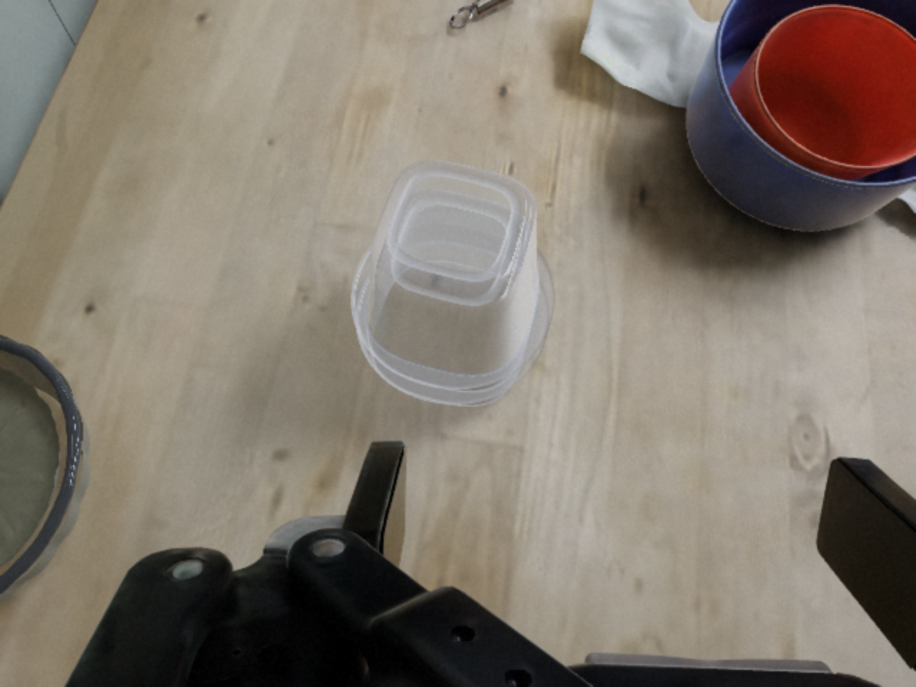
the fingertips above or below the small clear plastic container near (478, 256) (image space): Below
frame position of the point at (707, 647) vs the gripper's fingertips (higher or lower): Lower
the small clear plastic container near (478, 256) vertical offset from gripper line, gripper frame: Up by 0.035 m
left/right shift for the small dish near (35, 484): Left by 0.186 m
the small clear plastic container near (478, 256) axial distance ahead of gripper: 0.074 m
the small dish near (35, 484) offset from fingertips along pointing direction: 0.089 m
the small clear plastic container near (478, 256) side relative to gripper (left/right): Left
